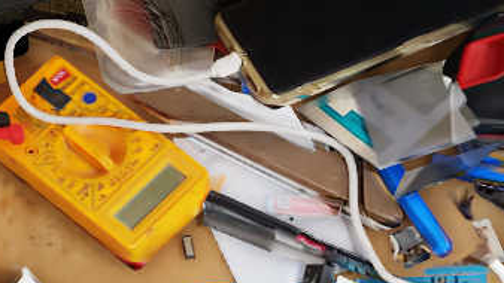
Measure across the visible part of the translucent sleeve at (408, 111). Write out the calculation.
True size ≈ 7.8 cm
Opposite edges: (333, 136), (463, 93)
Apparent size = sqrt((463 - 333)^2 + (136 - 93)^2) = 137 px
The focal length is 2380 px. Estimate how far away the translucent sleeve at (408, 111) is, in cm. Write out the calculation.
Depth = focal length * true size / apparent size = 2380 * 7.8 / 137 = 135.5 cm
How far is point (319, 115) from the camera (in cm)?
138.4
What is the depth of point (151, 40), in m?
1.41
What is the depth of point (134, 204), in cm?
134.9
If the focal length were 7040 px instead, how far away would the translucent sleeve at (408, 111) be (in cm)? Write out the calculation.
Depth = focal length * true size / apparent size = 7040 * 7.8 / 137 = 400.8 cm
